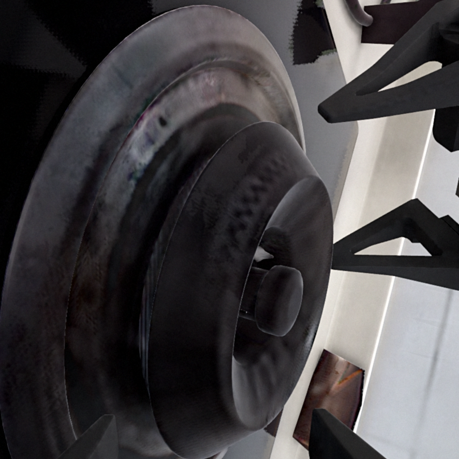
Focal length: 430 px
| pixel (367, 127) distance from viewpoint | 39.0 centimetres. |
| the burner cap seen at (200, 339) lateral offset from the fingertips | Left by 0.3 centimetres. |
| Image vertical correction to aim the jaws at the burner cap | Up. |
| wrist-cam end effector alignment to pixel (367, 127) | Right by 14.6 centimetres, up by 4.6 centimetres. |
| offset to pixel (44, 73), gripper frame | Left by 4.0 centimetres, up by 8.4 centimetres, forward by 2.5 centimetres. |
| the burner cap axial distance ahead of gripper | 2.5 centimetres. |
